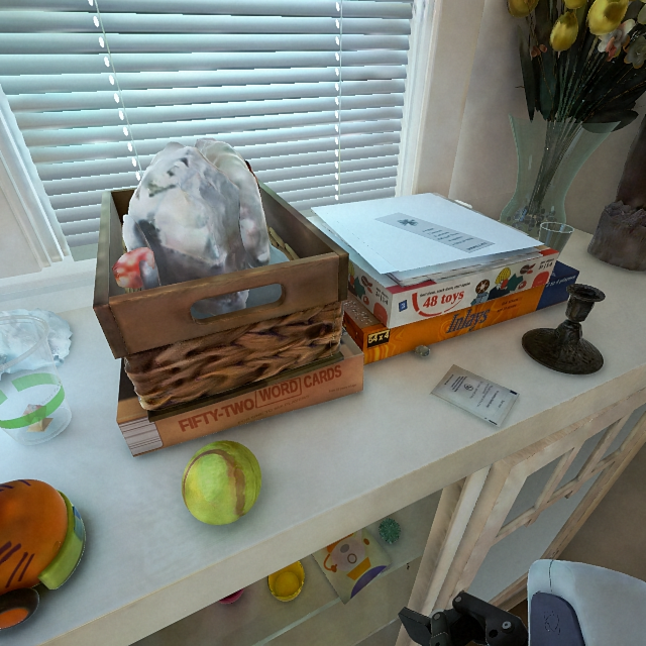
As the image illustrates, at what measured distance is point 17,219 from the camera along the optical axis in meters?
0.50

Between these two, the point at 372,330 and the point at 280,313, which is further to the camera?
the point at 372,330

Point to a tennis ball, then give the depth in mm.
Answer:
(217, 498), 278 mm

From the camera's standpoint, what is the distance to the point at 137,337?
0.27 meters

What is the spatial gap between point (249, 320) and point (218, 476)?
122 mm

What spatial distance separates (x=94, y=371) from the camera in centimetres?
46.6

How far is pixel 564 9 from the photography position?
1.959 ft

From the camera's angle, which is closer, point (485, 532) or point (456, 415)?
point (456, 415)

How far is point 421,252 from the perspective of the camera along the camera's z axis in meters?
0.47

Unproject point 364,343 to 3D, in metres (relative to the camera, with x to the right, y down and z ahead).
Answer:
(0.050, 0.025, 0.450)

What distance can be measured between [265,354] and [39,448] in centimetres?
25.4

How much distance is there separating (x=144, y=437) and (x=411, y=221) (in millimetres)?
448

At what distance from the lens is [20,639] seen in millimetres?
251

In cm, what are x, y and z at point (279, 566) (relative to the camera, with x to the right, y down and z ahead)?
(-3.9, 21.7, 33.5)

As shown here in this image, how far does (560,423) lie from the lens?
45.1cm

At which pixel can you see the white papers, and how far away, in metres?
(453, 213), 0.589 metres

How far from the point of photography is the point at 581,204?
819 millimetres

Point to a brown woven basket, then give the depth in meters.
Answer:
(242,362), 0.329 meters

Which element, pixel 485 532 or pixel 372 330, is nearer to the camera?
pixel 372 330

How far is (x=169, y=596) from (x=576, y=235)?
93.6 centimetres
